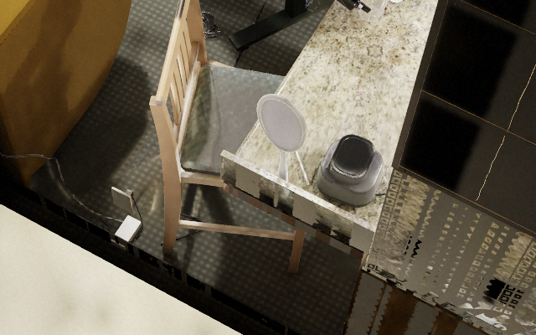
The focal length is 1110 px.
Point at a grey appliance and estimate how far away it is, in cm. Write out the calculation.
Position in the image: (355, 169)
Edge pixels: (338, 201), (365, 139)
Apparent size = sqrt((365 - 338)**2 + (201 - 139)**2) = 68 px
Actual size ~ 18.9 cm
Distance from the camera = focal length * actual size / apparent size = 1110 * 18.9 / 68 = 308.5 cm
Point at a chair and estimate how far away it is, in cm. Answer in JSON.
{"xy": [222, 121], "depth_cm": 358.6}
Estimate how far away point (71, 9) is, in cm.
373.4
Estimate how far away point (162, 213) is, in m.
4.117
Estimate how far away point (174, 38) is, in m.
3.242
